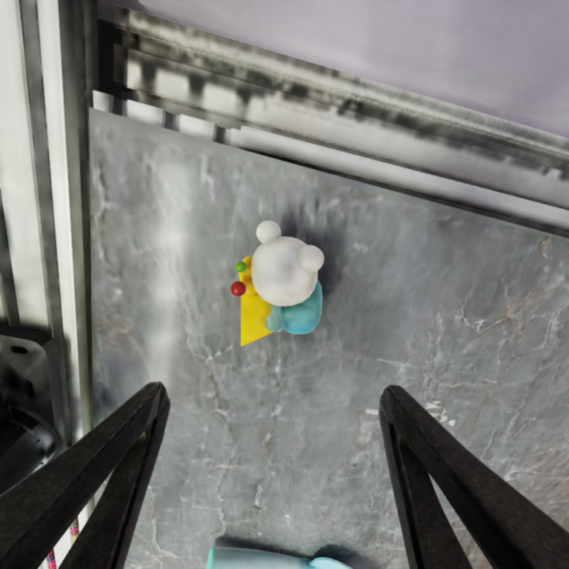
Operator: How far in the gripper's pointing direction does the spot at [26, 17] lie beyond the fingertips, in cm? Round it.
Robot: 12 centimeters forward.
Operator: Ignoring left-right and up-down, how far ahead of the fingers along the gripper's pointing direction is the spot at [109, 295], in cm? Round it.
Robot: 9 centimeters from the fingertips.
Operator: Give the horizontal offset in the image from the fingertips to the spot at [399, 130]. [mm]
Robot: Roughly 84 millimeters to the right for the spot at [399, 130].
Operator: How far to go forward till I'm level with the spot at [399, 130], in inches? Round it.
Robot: 6 inches from the fingertips.
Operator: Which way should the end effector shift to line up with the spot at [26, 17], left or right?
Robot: From what I can see, left.
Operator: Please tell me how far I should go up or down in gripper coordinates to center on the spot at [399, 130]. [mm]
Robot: The gripper's vertical error to the spot at [399, 130], expressed in its own frame, is 91 millimeters up.
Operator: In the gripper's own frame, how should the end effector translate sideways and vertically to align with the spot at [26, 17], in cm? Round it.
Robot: The sideways and vertical offset from the gripper's axis to the spot at [26, 17] is 13 centimeters to the left and 14 centimeters up.
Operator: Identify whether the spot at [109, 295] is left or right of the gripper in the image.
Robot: My answer: left.
